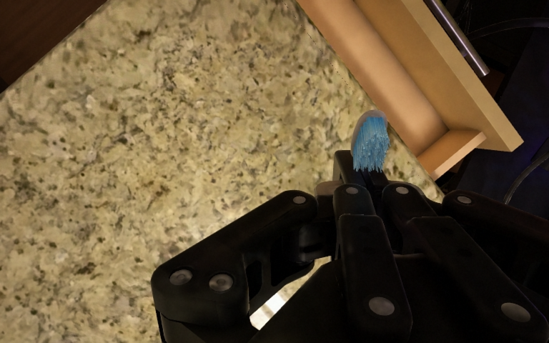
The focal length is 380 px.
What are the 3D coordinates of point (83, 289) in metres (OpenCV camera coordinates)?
(-0.173, 0.106, 0.340)

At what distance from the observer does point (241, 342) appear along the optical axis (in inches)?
3.20

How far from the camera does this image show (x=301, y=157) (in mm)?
339

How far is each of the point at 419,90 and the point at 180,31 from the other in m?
0.312

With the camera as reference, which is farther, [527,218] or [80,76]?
[80,76]

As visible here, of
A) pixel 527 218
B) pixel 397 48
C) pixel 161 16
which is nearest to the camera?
pixel 527 218

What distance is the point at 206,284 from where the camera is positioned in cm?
8.6

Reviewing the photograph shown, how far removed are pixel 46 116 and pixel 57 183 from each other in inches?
2.28

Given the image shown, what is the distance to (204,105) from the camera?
32.7 centimetres

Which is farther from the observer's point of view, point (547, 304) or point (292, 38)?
point (292, 38)

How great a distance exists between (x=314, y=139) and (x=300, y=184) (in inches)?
1.65

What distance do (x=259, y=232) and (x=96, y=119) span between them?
10.63 inches

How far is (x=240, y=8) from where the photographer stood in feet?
1.047

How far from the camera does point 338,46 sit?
468mm

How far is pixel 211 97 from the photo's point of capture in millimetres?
327

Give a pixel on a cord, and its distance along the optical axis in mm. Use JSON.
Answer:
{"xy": [540, 161], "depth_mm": 437}

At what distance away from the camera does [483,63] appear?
1.375 ft

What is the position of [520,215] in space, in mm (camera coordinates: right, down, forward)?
(72, 13, 111)
